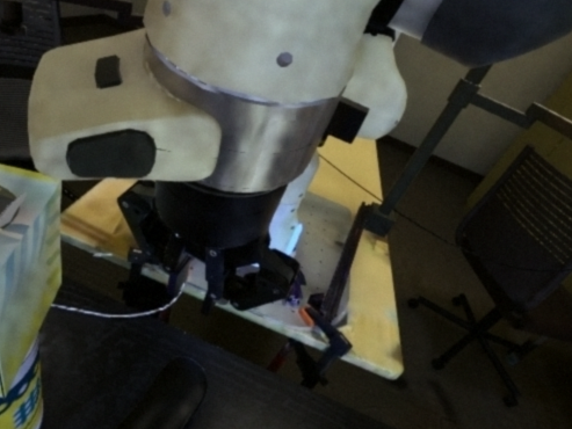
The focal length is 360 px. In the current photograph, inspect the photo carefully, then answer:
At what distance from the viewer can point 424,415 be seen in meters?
1.530

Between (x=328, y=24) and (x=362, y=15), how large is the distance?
0.016 m

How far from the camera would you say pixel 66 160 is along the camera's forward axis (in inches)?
4.90

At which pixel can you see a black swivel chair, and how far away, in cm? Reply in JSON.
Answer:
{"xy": [507, 239], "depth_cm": 148.0}

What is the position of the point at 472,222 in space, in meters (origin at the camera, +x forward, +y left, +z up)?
(1.702, -0.832, -0.027)

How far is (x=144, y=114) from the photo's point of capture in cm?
12.2

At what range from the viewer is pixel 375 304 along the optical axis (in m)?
0.776

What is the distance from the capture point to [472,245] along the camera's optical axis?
5.393 feet

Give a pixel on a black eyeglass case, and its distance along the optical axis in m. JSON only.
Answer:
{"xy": [186, 380], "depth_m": 0.483}

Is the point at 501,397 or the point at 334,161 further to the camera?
the point at 501,397

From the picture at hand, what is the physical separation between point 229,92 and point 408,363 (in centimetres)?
182.9

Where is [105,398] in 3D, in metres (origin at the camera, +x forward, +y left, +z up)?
(0.469, 0.242, -0.243)

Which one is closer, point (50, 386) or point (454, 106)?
point (50, 386)

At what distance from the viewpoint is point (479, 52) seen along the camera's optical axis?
173mm

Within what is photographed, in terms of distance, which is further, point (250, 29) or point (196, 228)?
point (196, 228)

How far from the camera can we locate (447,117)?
81.0cm

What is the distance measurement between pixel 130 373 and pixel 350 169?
94.4cm

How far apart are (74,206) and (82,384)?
338 millimetres

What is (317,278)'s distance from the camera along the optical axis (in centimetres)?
75.3
